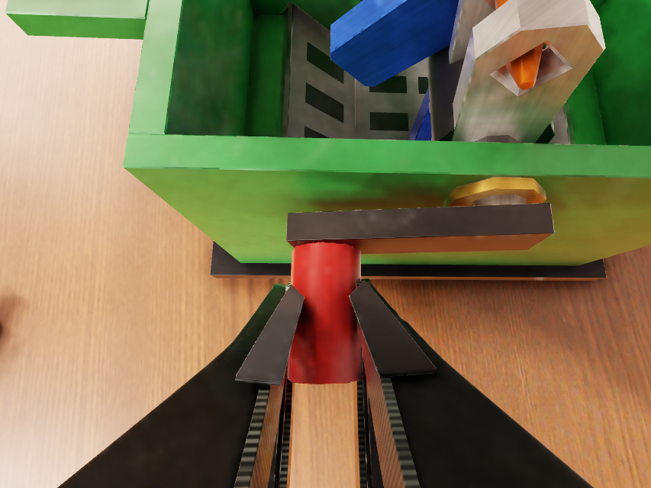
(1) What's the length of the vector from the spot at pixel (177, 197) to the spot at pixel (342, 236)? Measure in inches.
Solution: 1.7 in
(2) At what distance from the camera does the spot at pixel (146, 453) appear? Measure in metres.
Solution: 0.038 m
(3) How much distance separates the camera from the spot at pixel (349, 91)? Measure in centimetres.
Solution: 18.0 cm
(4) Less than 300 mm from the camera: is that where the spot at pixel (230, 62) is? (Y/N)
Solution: Y
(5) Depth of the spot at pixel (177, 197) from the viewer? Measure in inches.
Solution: 3.8 in
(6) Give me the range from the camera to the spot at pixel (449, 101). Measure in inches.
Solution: 3.4 in
